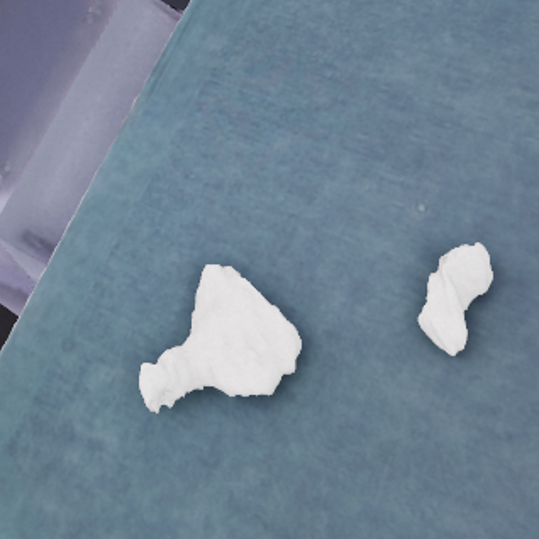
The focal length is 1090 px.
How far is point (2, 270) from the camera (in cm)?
105.3
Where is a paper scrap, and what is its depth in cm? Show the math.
Position in the image: (463, 272)
Endpoints: (434, 342), (475, 244)
Apparent span = √((475 - 434)² + (342 - 244)²) = 106 px
Real span ≈ 5.6 cm
Distance from the camera = focal length × real span / apparent span = 1090 × 5.6 / 106 = 57.6 cm
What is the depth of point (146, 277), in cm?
65.4
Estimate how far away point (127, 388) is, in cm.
62.8
